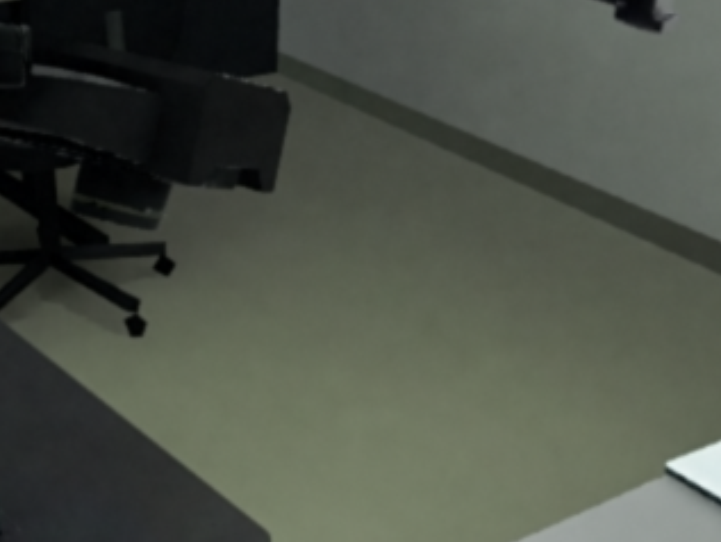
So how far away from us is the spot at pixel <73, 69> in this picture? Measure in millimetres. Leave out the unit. 273
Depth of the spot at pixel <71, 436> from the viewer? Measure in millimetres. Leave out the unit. 1021
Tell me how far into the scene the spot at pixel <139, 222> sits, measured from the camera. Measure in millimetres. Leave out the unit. 283
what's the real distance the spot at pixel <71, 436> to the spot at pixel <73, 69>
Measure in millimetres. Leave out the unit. 782
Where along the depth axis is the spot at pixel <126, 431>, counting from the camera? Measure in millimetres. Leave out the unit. 1030
